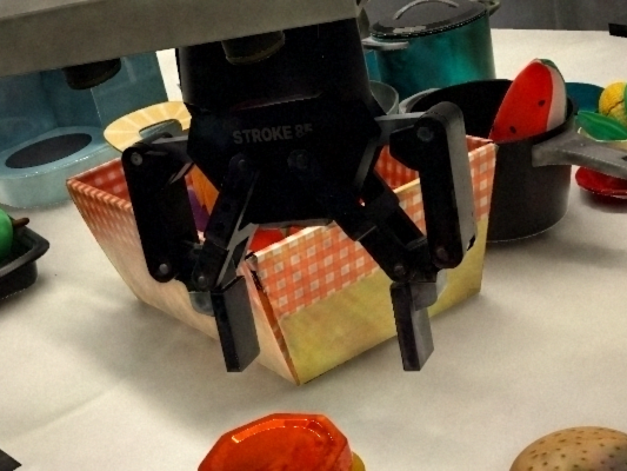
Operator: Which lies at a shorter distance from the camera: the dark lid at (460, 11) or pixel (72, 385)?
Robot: Pixel (72, 385).
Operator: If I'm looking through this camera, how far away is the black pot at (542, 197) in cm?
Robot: 76.5 centimeters.
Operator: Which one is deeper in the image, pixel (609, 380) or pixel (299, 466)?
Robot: Pixel (609, 380).
